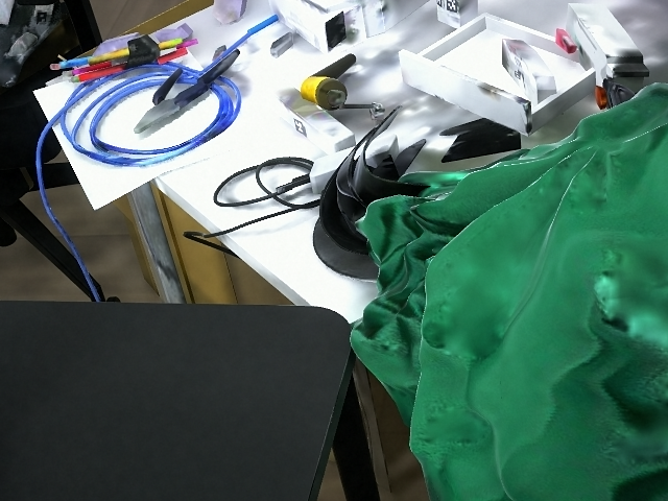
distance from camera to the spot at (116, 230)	2.7 m
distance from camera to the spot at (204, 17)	1.8 m
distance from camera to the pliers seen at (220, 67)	1.6 m
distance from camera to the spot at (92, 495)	1.1 m
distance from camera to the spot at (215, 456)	1.1 m
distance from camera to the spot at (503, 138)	1.5 m
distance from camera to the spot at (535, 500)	1.0 m
